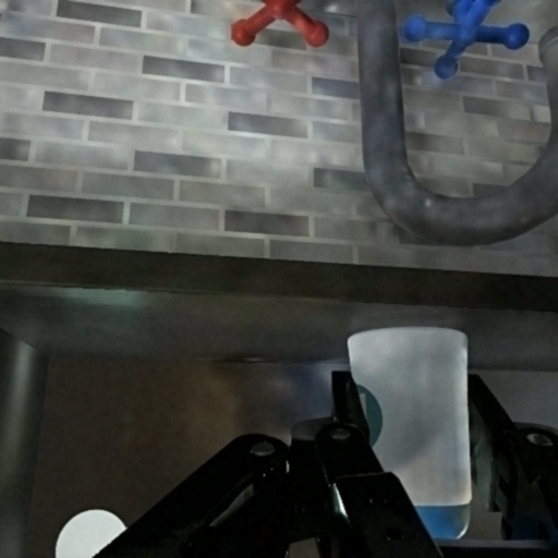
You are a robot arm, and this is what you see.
- Is it a move to the right to line the TCP up with the blue cross tap handle at column 422, row 27? Answer in JSON.
- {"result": true}
- Is it a move to the right to line the TCP up with the red cross tap handle at column 277, row 11? Answer in JSON.
- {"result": false}
- How far off are the gripper fingertips from the faucet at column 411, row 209? Report lengths in centimeters. Answer in JSON.
- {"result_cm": 7.5}
- Along the tool's up/down axis, how far is the red cross tap handle at column 277, row 11 from the gripper's pointing line? Report lengths in centimeters. Answer in JSON. Count up as positive.
- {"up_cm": 13.6}
- Homework: in the wrist camera image, how far above or below the gripper axis is the blue cross tap handle at column 422, row 27? Report lengths in centimeters. Answer in JSON. Use signs: + is up.
- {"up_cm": 13.2}
- From where this photo was taken, how far away is the red cross tap handle at column 277, row 11? Report lengths in centimeters. Answer in JSON.
- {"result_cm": 23.2}
